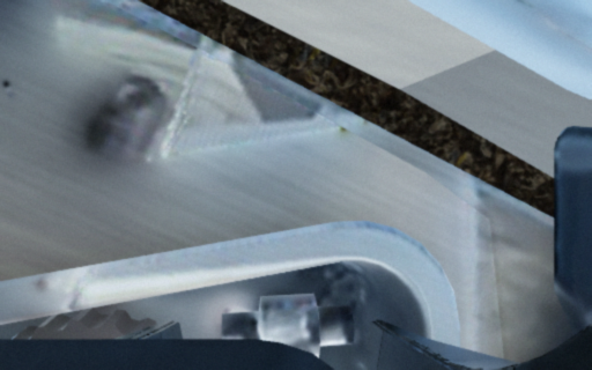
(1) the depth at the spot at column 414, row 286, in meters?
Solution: The spot at column 414, row 286 sits about 0.125 meters away.
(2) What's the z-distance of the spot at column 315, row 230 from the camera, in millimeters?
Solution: 121 millimeters from the camera.
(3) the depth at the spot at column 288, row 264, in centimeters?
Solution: Roughly 12.1 centimeters from the viewpoint.
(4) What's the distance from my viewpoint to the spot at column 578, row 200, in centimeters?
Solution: 15.7 centimeters from the camera.
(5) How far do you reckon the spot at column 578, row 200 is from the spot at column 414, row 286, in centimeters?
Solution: Around 7.4 centimeters, point to point.
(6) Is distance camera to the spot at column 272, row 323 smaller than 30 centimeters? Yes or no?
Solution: Yes
